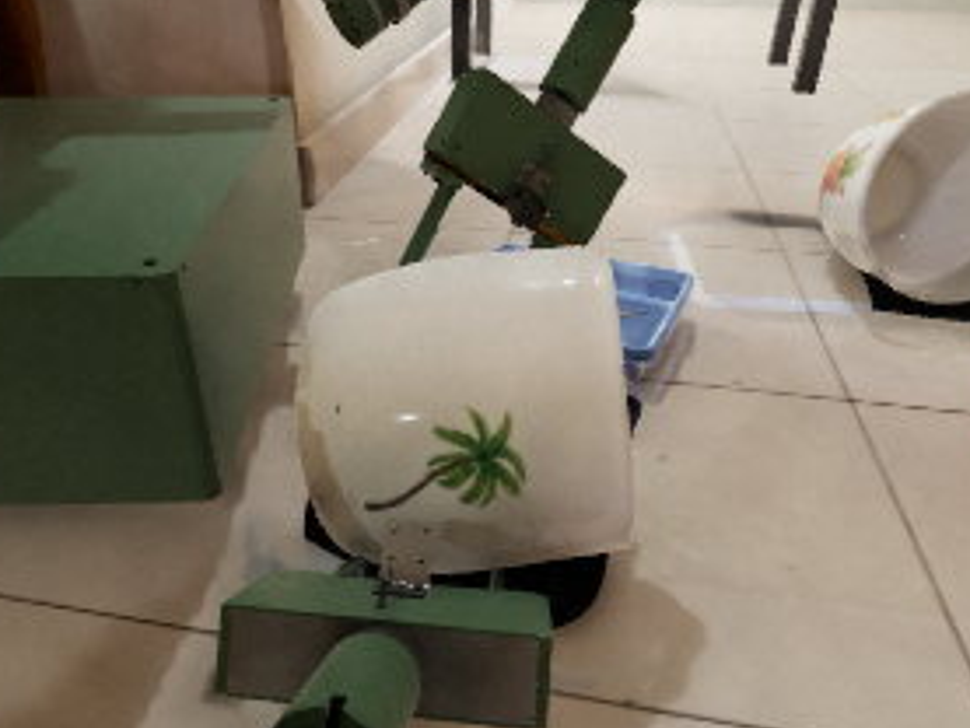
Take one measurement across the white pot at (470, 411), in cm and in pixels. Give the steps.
Actual span ≈ 20.0 cm
Edge pixels: (297, 429), (626, 397)
Span in pixels = √((626 - 297)² + (429 - 397)²) = 331 px
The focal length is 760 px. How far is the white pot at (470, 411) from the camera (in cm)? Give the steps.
Depth = focal length · actual span / span in pixels = 760 · 20.0 / 331 = 45.9 cm
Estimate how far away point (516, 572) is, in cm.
57.8
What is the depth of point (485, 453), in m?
0.44
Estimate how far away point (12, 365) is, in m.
0.51
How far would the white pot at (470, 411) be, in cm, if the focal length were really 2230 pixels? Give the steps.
Depth = focal length · actual span / span in pixels = 2230 · 20.0 / 331 = 134.7 cm
